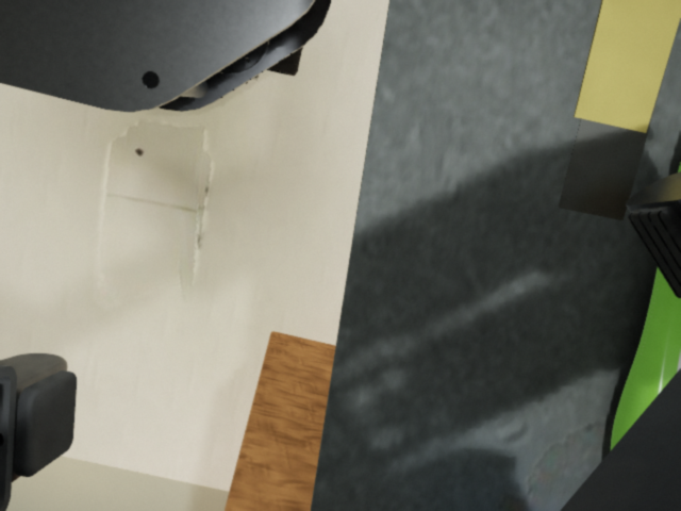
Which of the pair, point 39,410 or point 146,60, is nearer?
point 39,410

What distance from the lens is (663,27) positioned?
14.5 cm

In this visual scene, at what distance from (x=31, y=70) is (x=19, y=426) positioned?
420 millimetres

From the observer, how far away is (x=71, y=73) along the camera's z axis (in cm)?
47.6

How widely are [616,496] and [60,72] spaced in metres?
0.511

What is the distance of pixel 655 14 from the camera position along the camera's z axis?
0.145 metres

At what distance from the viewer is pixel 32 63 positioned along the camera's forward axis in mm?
474

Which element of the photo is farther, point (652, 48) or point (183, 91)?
point (183, 91)

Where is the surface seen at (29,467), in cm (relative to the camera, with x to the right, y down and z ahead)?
(-6.5, 4.4, 13.2)

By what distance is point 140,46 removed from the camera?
0.473 metres

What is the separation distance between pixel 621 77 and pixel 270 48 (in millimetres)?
541

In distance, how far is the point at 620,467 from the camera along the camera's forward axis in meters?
0.051

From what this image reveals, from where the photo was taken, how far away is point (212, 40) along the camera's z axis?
472mm

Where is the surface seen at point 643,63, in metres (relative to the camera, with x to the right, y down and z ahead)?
(0.070, -0.044, 0.147)

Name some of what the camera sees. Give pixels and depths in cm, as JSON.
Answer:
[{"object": "small scraper", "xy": [610, 153], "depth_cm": 15.2}]

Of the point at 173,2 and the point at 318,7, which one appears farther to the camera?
the point at 318,7

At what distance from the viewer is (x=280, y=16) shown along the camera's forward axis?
0.469m

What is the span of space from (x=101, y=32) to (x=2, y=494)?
41.6cm
